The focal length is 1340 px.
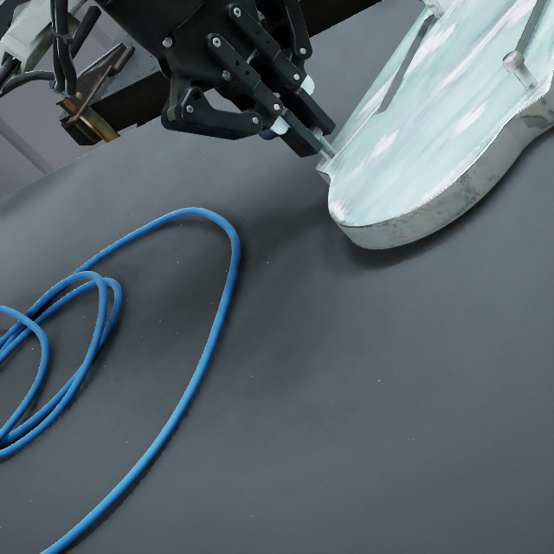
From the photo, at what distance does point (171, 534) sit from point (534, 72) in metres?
0.338

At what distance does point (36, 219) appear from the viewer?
54.34 inches

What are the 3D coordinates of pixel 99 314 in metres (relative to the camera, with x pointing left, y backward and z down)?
(0.134, -1.015, 0.028)

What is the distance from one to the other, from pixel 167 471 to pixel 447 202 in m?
0.234

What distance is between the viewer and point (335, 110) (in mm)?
1013

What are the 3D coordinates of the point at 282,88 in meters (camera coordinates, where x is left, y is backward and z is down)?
(-0.004, -0.865, -0.121)

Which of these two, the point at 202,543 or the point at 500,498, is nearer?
the point at 500,498

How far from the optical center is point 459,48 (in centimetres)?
86.8

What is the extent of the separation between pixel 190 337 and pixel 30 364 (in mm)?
234

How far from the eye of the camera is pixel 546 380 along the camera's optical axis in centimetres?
61.5

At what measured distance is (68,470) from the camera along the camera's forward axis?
35.96 inches

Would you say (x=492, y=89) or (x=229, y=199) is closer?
(x=492, y=89)

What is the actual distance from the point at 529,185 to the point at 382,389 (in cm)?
14.3

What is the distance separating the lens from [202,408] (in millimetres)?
837

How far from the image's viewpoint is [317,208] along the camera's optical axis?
36.12 inches

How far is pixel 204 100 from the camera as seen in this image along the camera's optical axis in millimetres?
818

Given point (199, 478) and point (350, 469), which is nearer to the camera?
point (350, 469)

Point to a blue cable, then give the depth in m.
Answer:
[27,325], 1.126 m
